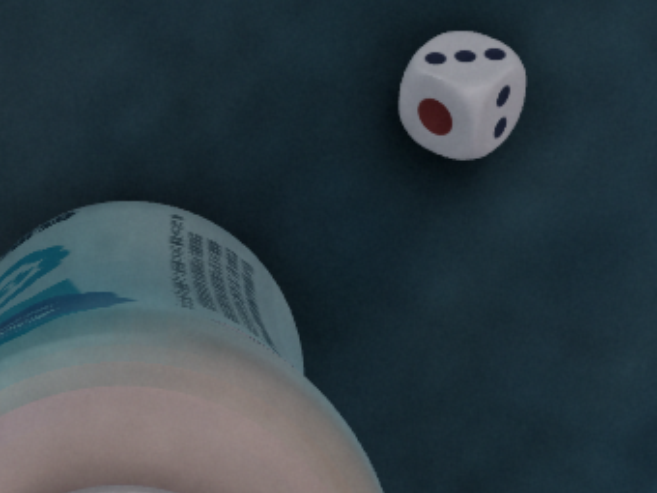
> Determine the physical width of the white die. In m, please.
Best guess: 0.023 m.
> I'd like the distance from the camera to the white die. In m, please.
Its depth is about 0.294 m.
